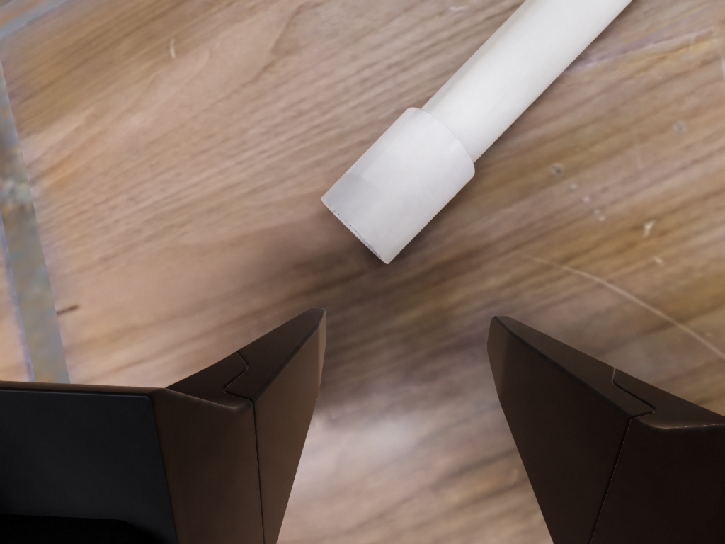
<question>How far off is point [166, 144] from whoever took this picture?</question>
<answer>It's roughly 7 inches from the lens.</answer>
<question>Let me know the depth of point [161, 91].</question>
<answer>The depth is 8 inches.</answer>
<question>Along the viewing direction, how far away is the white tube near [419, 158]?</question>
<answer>Approximately 5 inches.</answer>
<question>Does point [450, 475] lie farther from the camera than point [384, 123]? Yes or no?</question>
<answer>no</answer>
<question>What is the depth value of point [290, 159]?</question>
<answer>Approximately 7 inches.</answer>
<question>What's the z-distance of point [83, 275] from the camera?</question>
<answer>Somewhere near 7 inches.</answer>
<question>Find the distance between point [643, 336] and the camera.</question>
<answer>Depth: 6 inches.</answer>
